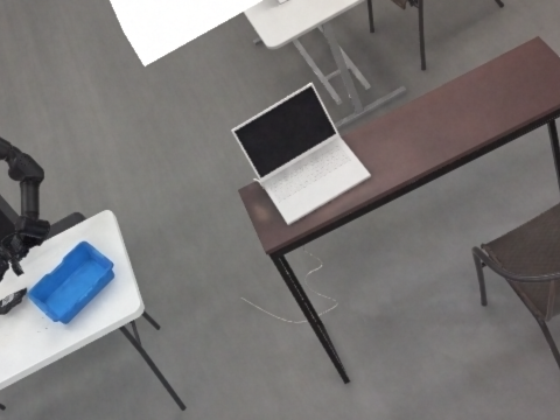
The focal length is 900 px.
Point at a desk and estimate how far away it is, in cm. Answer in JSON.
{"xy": [463, 138], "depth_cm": 300.4}
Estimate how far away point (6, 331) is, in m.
3.591
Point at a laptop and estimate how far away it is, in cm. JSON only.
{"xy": [300, 159], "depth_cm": 323.1}
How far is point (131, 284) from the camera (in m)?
3.480
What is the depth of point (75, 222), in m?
4.619
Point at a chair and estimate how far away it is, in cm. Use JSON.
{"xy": [482, 264], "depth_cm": 335.2}
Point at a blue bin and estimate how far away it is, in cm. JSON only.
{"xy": [72, 280], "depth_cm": 361.9}
